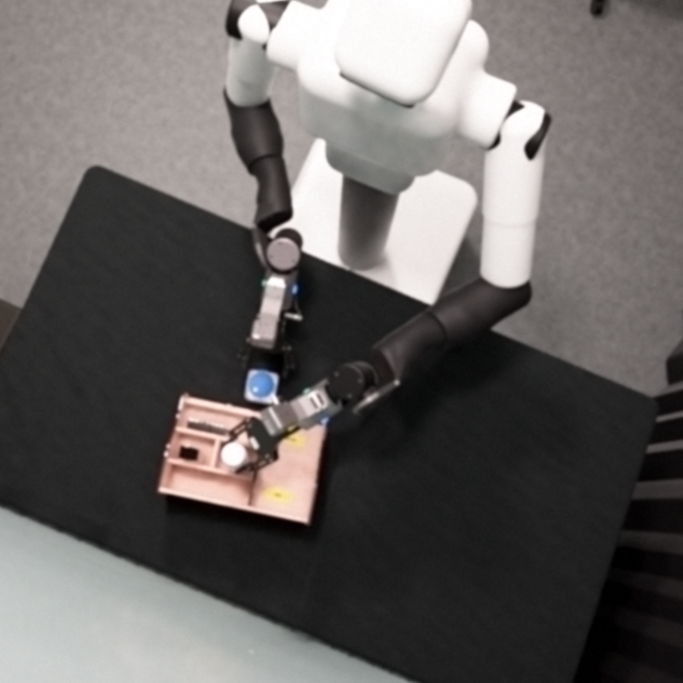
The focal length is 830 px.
> depth of the spot at pixel (83, 409)
(in m)
around 1.61 metres
> Is it the spot at pixel (307, 20) or the spot at pixel (398, 630) that's closer to the camera?
the spot at pixel (307, 20)
> Work out how far the spot at pixel (436, 385) is from the camera's viewpoint. (in m)
around 1.68 metres
> What depth would a depth sensor at the camera report for the spot at pixel (522, 588)? (in m)
around 1.61 metres
